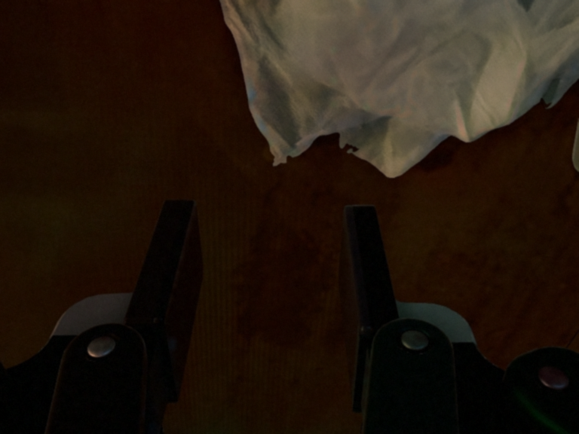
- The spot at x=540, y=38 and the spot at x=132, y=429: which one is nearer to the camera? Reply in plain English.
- The spot at x=132, y=429 is in front.
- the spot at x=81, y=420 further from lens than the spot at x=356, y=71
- no
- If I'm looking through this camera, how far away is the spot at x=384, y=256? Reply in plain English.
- Its depth is about 10.4 cm.
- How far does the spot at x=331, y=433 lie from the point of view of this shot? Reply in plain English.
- The depth is 36.2 cm.
